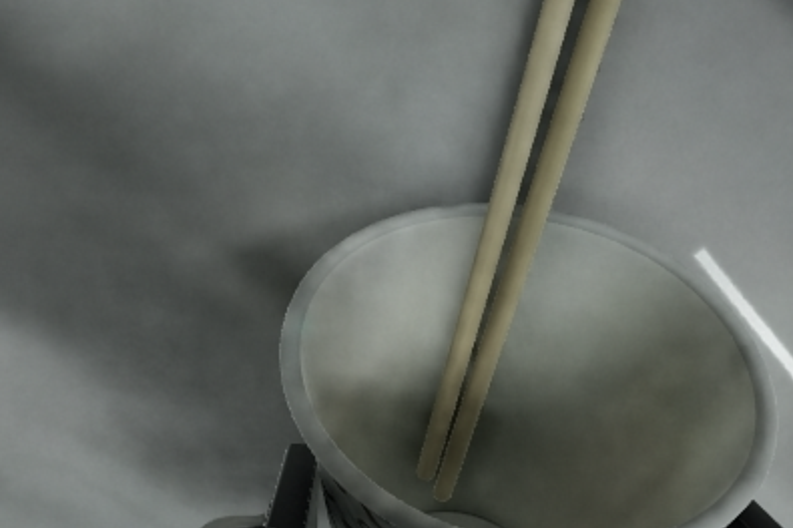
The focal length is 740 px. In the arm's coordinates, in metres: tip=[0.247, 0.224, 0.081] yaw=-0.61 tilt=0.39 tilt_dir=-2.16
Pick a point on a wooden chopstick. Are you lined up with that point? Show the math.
Wooden chopstick: at (510, 278)
Where the gripper would land: (479, 406)
Error right in the image ≈ 0.001 m
Error up in the image ≈ 0.039 m
Image right, in the arm's axes = (cos(yaw), sin(yaw)) = (cos(-0.61), sin(-0.61)) = (0.820, -0.573)
Image up, in the arm's axes = (-sin(yaw), cos(yaw)) = (0.573, 0.820)
Move = error right * image right + error up * image up = 0.001 * (0.820, -0.573) + 0.039 * (0.573, 0.820) = (0.023, 0.031) m
New position = tip + move = (0.247, 0.224) + (0.023, 0.031) = (0.270, 0.255) m
Distance to move = sqrt(0.023^2 + 0.031^2) = 0.039 m
Lined up (within 0.02 m)? 0.039 >= 0.02, so no
